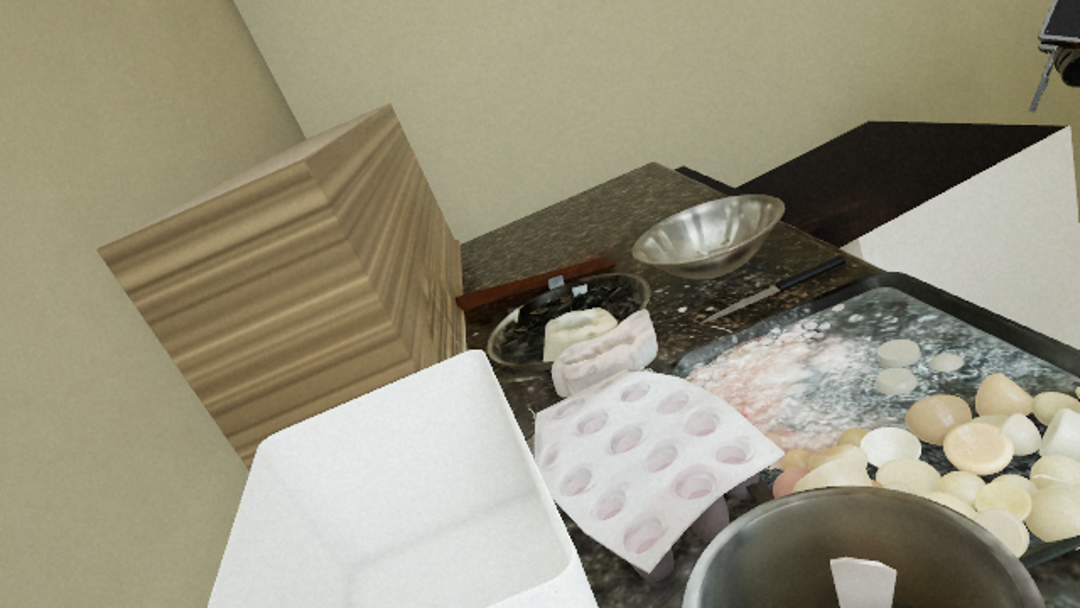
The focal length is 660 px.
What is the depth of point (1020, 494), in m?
0.485
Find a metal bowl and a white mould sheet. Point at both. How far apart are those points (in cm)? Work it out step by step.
Metal bowl: at (719, 249), depth ≈ 112.5 cm
White mould sheet: at (679, 441), depth ≈ 63.9 cm
Difference across the image ≈ 28.2 cm
Depth difference = 112.5 - 63.9 = 48.6 cm
Distance = sqrt(difference across the image^2 + depth difference^2) = sqrt(28.2^2 + 48.6^2) = 56.2 cm
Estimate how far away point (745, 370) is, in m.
0.776
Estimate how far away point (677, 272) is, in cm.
102.2
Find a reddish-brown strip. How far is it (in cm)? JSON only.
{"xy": [498, 294], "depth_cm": 131.9}
